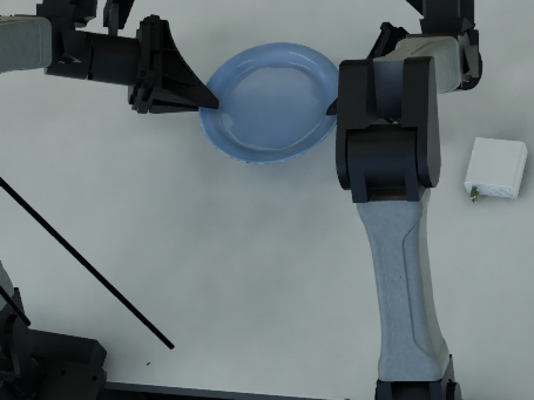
Using depth, how far is the blue plate at <265, 78> from the white charger at <505, 174>?
Looks like 1.1 ft.
Can I get the width of the white charger at <505, 174>?
I'd estimate 0.2 ft.
